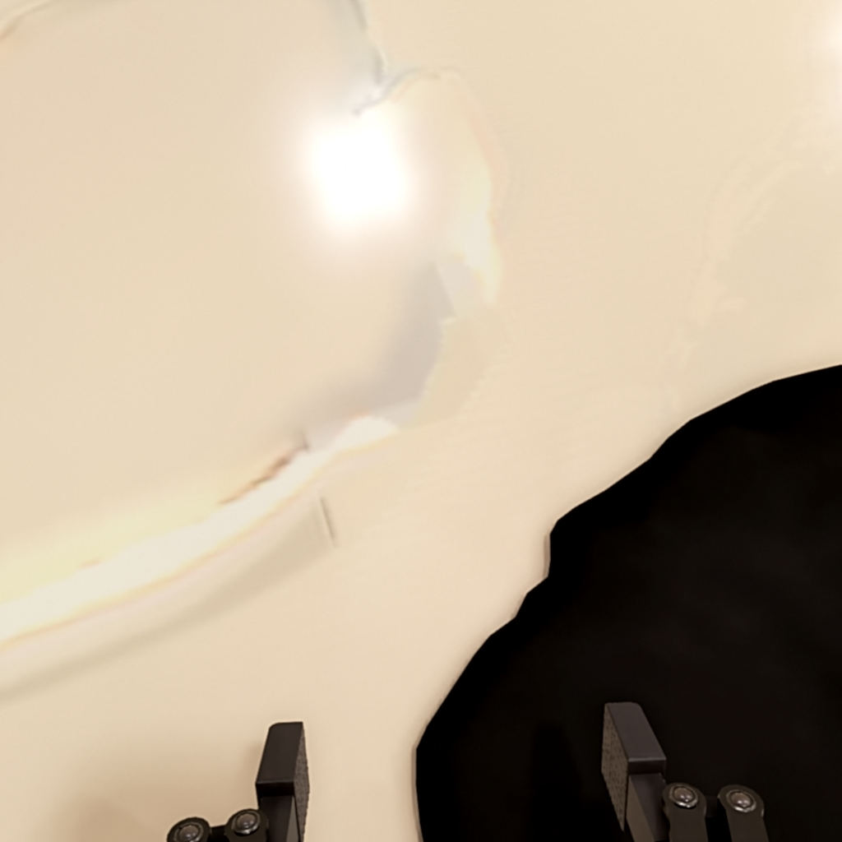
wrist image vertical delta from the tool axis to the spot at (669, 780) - 2.8 centimeters down
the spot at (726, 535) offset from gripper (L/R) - 8.2 centimeters to the right
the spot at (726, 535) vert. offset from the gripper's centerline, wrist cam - 1.8 centimeters up
